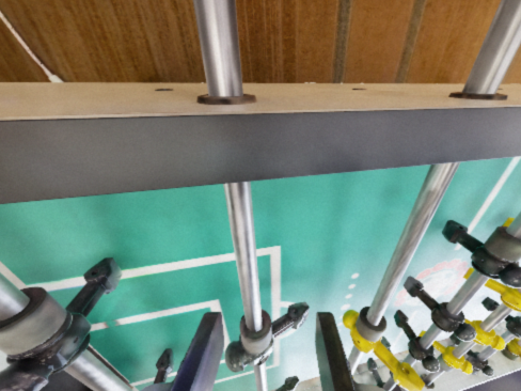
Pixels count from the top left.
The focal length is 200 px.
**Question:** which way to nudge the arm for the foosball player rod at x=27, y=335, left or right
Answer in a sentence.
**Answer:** To reach the foosball player rod at x=27, y=335, the hand has to go left.

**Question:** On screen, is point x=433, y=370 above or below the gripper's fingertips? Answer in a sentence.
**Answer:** Point x=433, y=370 appears below the gripper's fingertips in the image.

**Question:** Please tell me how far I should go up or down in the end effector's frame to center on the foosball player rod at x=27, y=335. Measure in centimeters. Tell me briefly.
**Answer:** Go 3.6cm down.

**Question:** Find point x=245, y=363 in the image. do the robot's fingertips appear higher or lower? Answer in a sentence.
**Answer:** In the image, the robot's fingertips appear higher than point x=245, y=363.

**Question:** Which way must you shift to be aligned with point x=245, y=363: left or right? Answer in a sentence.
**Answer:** Compared with the jaws, point x=245, y=363 is off to the left.

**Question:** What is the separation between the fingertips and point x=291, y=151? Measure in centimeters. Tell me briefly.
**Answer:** The distance from the fingertips to point x=291, y=151 is 7.9cm.

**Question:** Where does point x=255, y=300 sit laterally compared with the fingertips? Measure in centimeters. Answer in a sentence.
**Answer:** The lateral move that lines the hand up with point x=255, y=300 is 1.6cm to the left.

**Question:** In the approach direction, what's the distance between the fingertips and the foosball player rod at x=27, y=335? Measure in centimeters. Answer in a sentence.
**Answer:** In the gripper's forward direction, the gap from the tips to the foosball player rod at x=27, y=335 measures 2.3cm.

